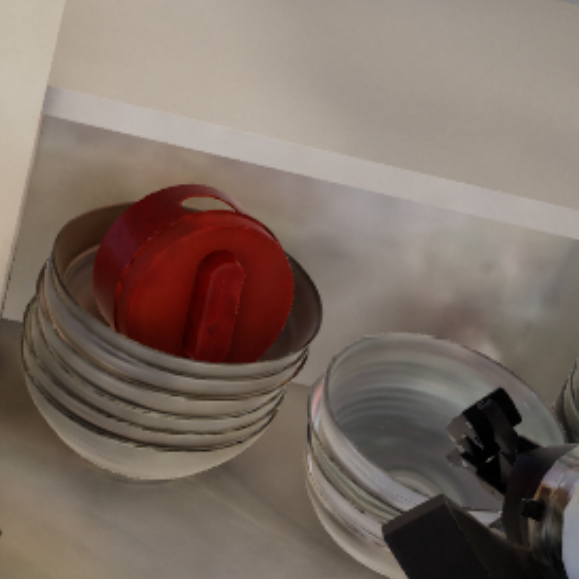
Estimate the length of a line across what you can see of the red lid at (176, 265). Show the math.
Actual span ≈ 13.2 cm
Edges: (108, 231), (286, 320)
Apparent span = √((286 - 108)² + (320 - 231)²) = 199 px
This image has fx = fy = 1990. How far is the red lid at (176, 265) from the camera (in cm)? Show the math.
Distance from the camera = focal length × actual span / apparent span = 1990 × 13.2 / 199 = 132.0 cm
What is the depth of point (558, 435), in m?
1.342
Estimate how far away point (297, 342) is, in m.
1.315
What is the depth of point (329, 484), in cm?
128.8
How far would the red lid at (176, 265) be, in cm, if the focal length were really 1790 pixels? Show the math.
Distance from the camera = focal length × actual span / apparent span = 1790 × 13.2 / 199 = 118.7 cm
